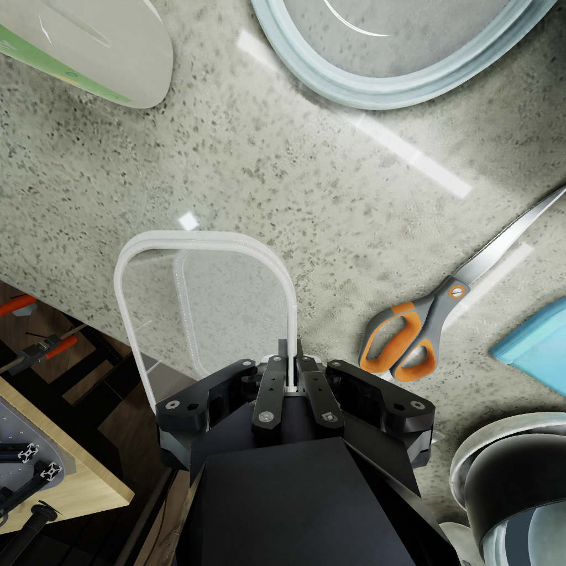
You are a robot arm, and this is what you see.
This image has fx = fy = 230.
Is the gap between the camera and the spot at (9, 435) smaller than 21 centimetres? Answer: No.
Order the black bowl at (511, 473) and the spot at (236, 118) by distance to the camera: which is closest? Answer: The spot at (236, 118).
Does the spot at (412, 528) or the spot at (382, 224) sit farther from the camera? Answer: The spot at (382, 224).
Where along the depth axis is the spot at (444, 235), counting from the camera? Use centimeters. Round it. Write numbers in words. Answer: Eighteen centimetres.
